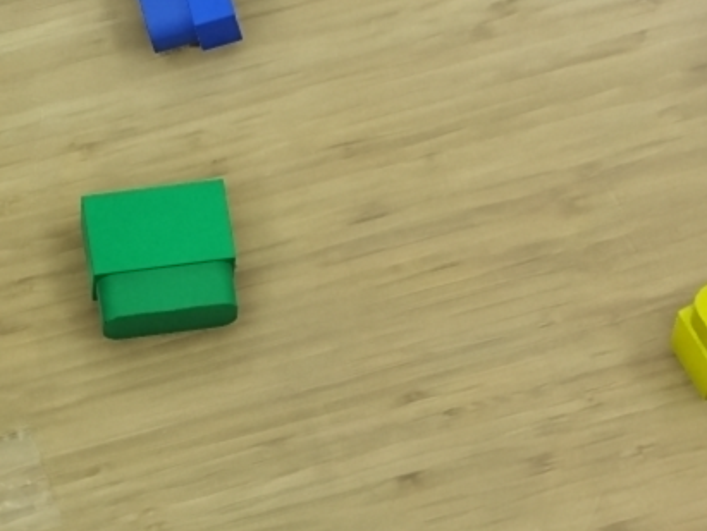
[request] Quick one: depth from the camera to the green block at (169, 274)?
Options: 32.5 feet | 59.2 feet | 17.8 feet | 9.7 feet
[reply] 9.7 feet
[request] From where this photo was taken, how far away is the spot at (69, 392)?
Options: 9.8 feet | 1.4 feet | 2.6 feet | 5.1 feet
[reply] 9.8 feet
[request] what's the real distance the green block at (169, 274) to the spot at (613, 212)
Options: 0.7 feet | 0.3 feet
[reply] 0.7 feet
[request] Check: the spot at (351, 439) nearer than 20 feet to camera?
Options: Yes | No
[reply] Yes
